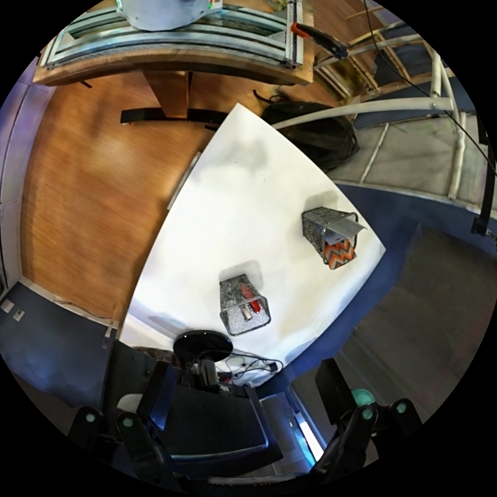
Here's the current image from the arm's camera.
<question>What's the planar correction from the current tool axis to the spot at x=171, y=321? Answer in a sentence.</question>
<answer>The sideways and vertical offset from the gripper's axis to the spot at x=171, y=321 is 7.3 inches to the left and 9.0 inches down.</answer>
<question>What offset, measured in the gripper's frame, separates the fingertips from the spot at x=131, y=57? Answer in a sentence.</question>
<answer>Go 7.7 inches to the left, 14.4 inches up and 6.4 inches forward.</answer>
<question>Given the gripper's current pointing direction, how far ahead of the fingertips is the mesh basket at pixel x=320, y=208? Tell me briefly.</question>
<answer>12.9 inches from the fingertips.</answer>
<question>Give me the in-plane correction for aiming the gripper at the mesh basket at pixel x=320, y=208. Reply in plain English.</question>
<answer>7.5 inches to the right and 2.8 inches up in the gripper frame.</answer>
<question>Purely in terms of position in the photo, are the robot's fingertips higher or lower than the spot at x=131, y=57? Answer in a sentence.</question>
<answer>In the photo, the robot's fingertips appear lower than the spot at x=131, y=57.</answer>
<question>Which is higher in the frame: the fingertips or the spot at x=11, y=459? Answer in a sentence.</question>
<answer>In the frame, the fingertips appear higher than the spot at x=11, y=459.</answer>
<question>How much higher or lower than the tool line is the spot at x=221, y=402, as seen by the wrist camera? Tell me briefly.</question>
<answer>16.1 inches down in the tool frame.</answer>
